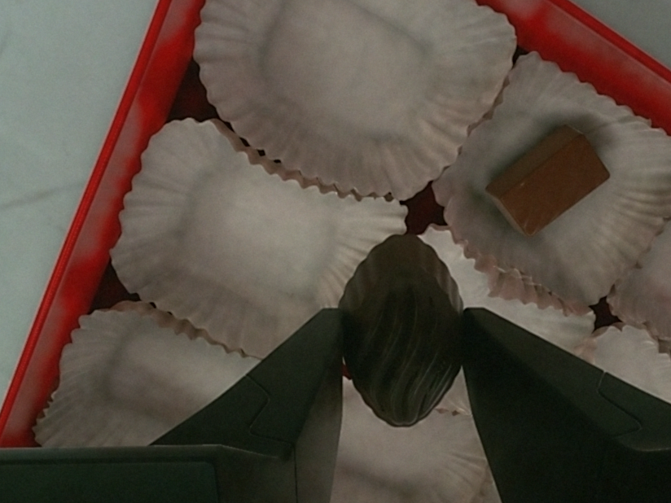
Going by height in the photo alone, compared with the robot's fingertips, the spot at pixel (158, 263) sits higher.
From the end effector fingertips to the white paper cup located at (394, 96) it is 10 centimetres.
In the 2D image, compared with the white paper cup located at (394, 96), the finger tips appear lower.
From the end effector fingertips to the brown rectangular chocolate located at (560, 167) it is 10 centimetres.
